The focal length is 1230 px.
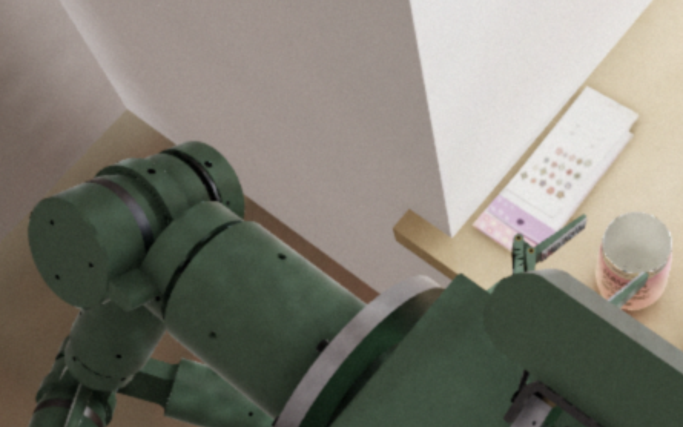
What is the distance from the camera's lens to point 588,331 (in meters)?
0.58

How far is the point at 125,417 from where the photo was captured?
6.709 feet

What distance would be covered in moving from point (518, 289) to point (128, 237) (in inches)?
15.10

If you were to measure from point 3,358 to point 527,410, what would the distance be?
168.0 cm

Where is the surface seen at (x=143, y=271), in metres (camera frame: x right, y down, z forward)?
(-0.145, 0.042, 0.897)

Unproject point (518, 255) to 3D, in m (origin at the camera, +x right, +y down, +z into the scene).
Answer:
(0.190, 0.045, 1.312)

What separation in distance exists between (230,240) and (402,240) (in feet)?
2.33

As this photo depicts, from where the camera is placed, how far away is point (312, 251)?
2122mm

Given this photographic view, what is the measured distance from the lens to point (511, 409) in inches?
23.23

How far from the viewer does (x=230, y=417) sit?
1.23 metres

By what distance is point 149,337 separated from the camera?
1.08 meters

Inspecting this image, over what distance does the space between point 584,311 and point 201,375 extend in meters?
0.71

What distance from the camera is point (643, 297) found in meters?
1.42

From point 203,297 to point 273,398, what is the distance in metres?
0.09

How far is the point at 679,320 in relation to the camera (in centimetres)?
145.4

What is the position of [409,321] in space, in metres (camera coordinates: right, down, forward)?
(0.047, 0.075, 0.843)

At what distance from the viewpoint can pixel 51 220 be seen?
899 mm
